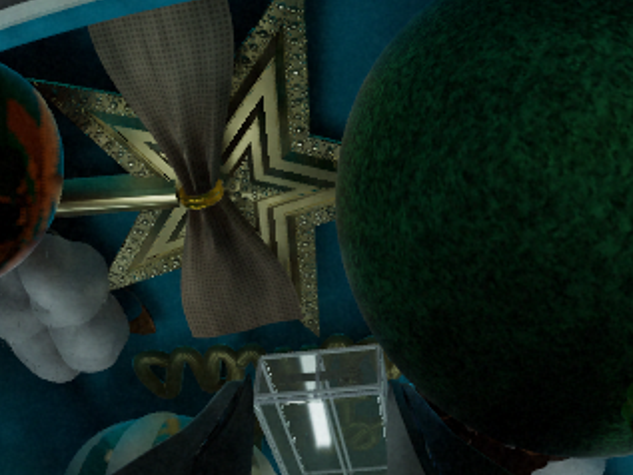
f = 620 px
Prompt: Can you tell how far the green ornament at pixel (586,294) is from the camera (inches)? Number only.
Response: 2.2

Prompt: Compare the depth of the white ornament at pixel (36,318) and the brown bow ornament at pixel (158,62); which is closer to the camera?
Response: brown bow ornament

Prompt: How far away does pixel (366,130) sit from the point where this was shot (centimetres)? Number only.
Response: 7.5

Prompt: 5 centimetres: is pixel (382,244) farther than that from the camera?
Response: yes

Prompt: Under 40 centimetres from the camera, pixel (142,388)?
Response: yes

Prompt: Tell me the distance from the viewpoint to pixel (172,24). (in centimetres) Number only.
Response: 10.3

